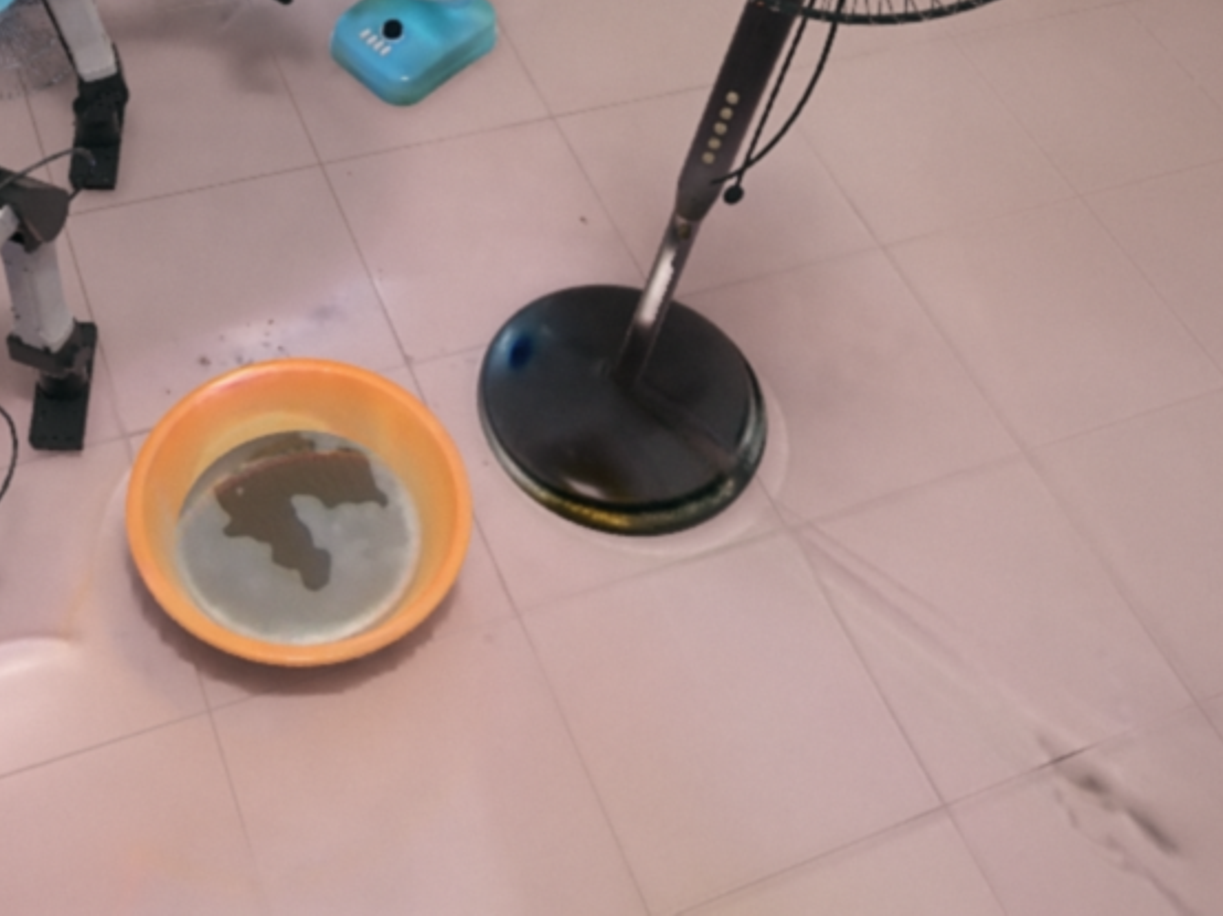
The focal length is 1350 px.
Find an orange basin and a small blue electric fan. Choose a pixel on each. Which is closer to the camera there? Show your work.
Orange basin: at (323, 477), depth ~ 176.4 cm
Small blue electric fan: at (385, 43), depth ~ 221.1 cm
Depths: 176.4 < 221.1
Answer: orange basin
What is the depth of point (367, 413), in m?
1.768
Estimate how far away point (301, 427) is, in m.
1.797
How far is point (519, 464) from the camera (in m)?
1.814
